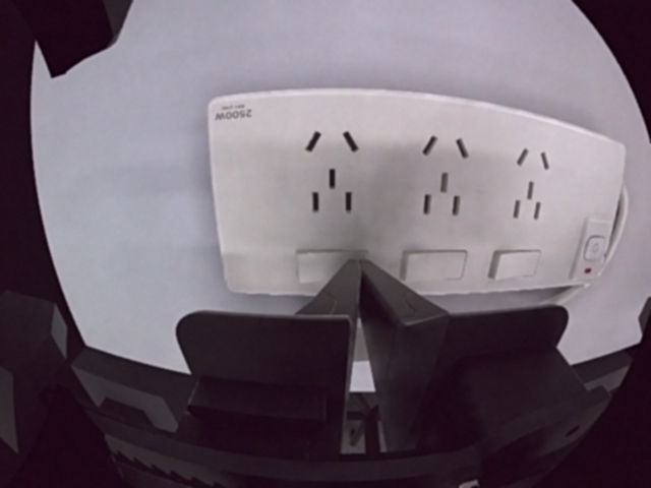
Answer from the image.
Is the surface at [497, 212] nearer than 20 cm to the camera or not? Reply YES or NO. YES
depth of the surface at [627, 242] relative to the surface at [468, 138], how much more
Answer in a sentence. I'd say 3.6 cm.
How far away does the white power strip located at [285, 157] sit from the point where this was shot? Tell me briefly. Depth: 10.1 cm.
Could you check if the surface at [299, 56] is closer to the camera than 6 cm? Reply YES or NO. NO
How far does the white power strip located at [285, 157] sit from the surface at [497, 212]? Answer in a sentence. They're about 9.0 cm apart.
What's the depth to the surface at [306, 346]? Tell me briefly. 4.1 cm, roughly.
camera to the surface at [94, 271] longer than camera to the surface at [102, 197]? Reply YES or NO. YES
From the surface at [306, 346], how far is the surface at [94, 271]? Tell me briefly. Somewhere around 19.8 cm.
